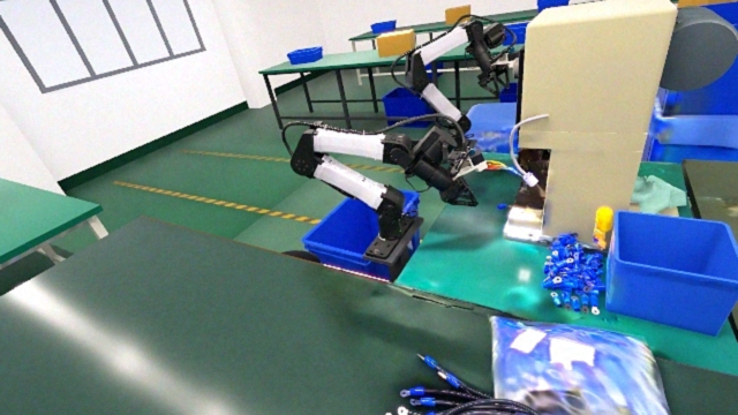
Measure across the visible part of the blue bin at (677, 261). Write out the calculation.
Actual size ≈ 21.9 cm
Opposite edges: (667, 325), (679, 216)
Size in the image = √((679 - 667)² + (325 - 216)²) = 110 px
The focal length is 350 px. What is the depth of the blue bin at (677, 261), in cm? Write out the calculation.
Depth = focal length × actual size / size in the image = 350 × 21.9 / 110 = 69.7 cm
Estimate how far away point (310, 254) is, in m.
1.53
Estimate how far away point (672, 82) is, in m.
0.66
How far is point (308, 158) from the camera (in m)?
0.90
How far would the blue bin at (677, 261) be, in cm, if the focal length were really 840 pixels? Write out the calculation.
Depth = focal length × actual size / size in the image = 840 × 21.9 / 110 = 167.2 cm
